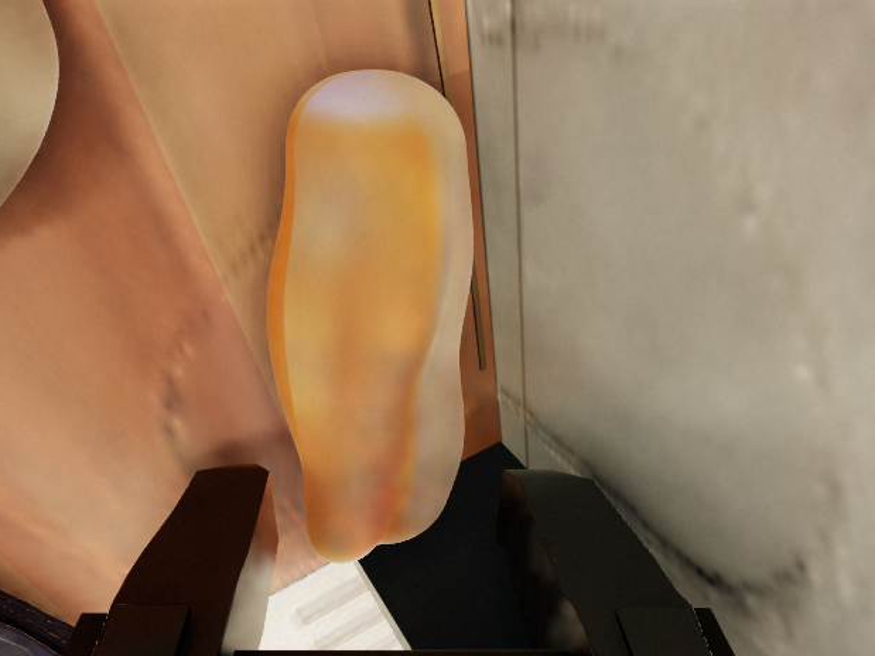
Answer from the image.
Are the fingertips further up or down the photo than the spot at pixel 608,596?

In the photo, the fingertips appear further up.

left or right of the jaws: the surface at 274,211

I'd say left.

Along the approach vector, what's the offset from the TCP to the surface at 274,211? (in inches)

Something like 0.4 inches.

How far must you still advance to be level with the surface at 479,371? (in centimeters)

That'd be 3.1 centimeters.

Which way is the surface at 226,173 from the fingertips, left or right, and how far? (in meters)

Roughly 0.028 meters to the left for the surface at 226,173.

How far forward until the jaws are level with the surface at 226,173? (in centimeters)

About 0.8 centimeters.

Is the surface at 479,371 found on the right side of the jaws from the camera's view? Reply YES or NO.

YES

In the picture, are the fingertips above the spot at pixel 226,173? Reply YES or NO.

NO.

